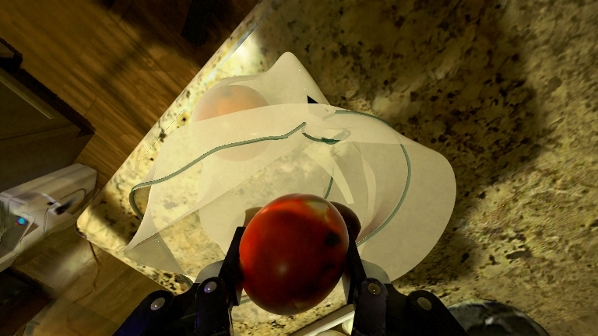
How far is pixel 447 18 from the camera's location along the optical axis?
0.17 meters

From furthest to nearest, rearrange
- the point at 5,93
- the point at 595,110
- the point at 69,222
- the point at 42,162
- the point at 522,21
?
1. the point at 69,222
2. the point at 42,162
3. the point at 5,93
4. the point at 595,110
5. the point at 522,21

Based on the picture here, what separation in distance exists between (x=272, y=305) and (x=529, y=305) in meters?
0.47

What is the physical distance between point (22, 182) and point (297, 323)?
1574 mm

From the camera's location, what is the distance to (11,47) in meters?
1.01

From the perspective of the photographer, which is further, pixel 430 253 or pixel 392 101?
pixel 430 253

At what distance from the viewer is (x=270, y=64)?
7.62 inches

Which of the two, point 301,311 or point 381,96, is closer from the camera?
point 301,311

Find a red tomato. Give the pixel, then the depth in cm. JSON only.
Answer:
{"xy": [308, 249], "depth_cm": 9.4}

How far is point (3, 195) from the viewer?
0.92m

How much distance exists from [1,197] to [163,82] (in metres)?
0.87

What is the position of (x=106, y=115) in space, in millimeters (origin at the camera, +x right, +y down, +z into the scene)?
(-1074, -293, 1134)

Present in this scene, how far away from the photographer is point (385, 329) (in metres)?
0.07

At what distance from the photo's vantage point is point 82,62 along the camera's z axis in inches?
40.50

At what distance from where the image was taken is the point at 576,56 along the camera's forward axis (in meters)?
0.18

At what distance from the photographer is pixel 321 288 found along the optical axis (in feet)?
0.32

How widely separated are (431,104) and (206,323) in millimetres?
244

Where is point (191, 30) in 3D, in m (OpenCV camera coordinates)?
(-0.464, -0.591, 0.875)
